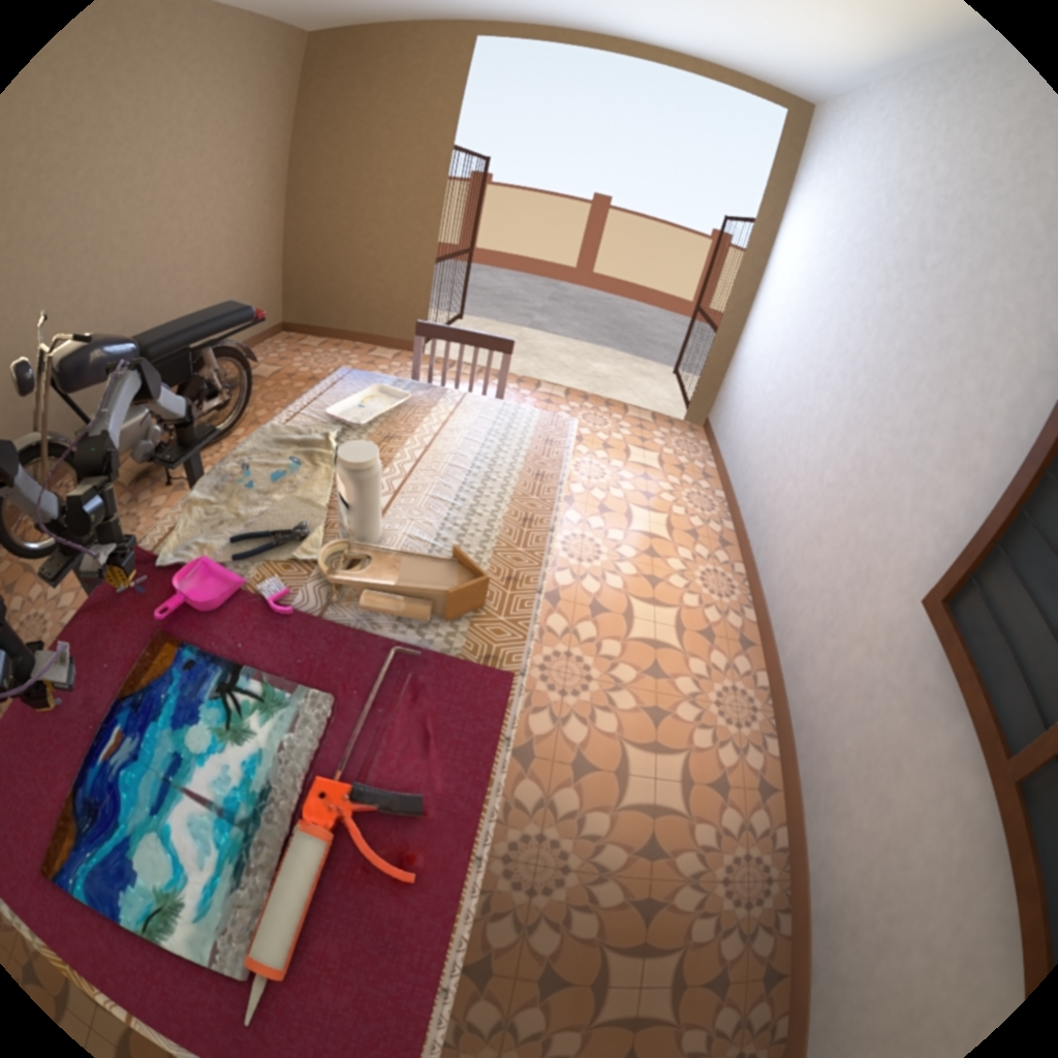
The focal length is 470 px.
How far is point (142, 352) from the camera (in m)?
1.55
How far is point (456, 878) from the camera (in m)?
0.51
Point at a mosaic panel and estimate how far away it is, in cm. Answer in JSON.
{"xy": [187, 871], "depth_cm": 39.4}
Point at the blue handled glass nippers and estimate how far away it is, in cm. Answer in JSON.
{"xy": [301, 533], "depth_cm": 89.8}
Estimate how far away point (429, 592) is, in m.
0.81
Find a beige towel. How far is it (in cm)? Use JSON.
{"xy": [274, 502], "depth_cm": 97.6}
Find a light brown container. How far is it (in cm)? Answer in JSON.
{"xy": [442, 579], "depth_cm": 83.1}
